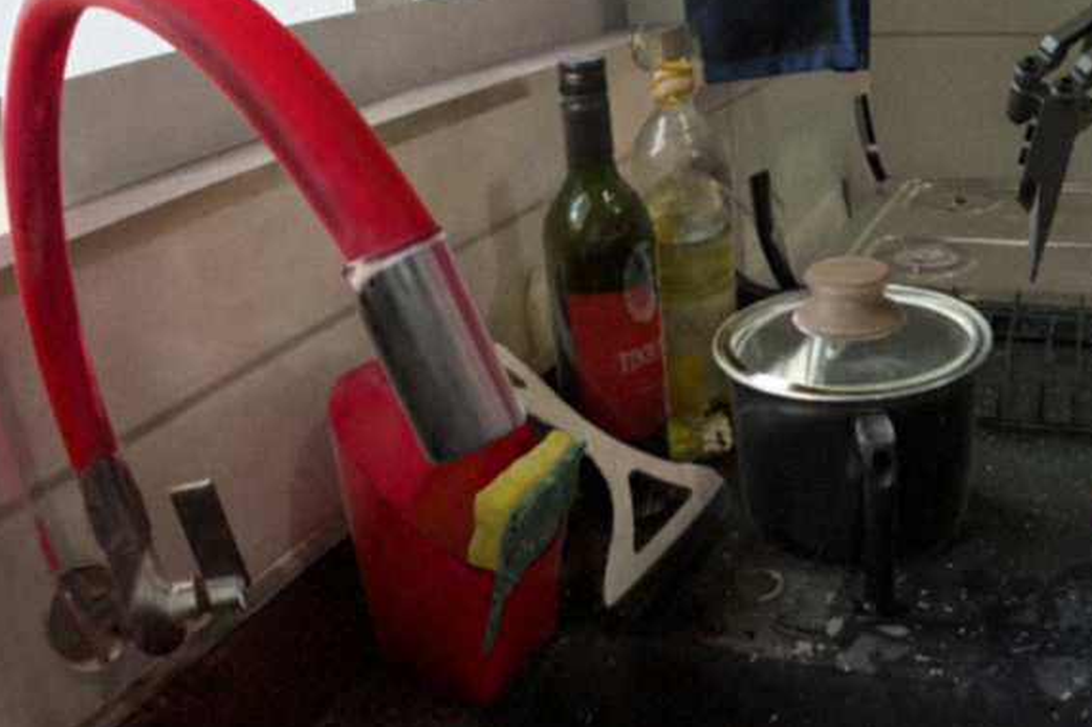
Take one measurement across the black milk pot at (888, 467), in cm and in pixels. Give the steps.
True size ≈ 14.3 cm
Edge pixels: (743, 497), (969, 486)
Apparent size = √((969 - 743)² + (497 - 486)²) = 226 px
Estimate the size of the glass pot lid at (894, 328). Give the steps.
True size ≈ 17.1 cm
Edge pixels: (721, 328), (990, 328)
Apparent size = 990 - 721 = 269 px
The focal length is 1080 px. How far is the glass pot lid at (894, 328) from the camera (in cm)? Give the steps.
Depth = focal length × true size / apparent size = 1080 × 17.1 / 269 = 68.7 cm
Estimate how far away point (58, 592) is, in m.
0.409
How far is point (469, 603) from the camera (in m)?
0.519
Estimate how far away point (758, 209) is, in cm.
110.7
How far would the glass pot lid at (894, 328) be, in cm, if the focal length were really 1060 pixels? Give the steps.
Depth = focal length × true size / apparent size = 1060 × 17.1 / 269 = 67.4 cm
